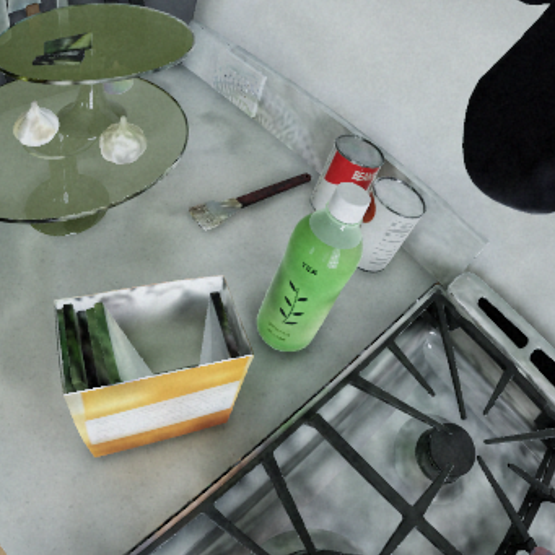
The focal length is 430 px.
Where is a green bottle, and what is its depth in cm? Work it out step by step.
Location: (290, 318)
Endpoints: (278, 264), (340, 294)
Span in pixels = √((340 - 278)² + (294 - 264)²) = 69 px
Real span ≈ 6.3 cm
Depth = focal length · real span / span in pixels = 430 · 6.3 / 69 = 39.3 cm
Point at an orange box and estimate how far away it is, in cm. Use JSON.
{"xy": [157, 324], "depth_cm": 34.6}
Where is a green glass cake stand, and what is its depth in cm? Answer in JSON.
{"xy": [152, 39], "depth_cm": 37.8}
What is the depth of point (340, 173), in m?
0.556
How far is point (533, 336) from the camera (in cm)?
53.0
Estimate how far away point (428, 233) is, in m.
0.598
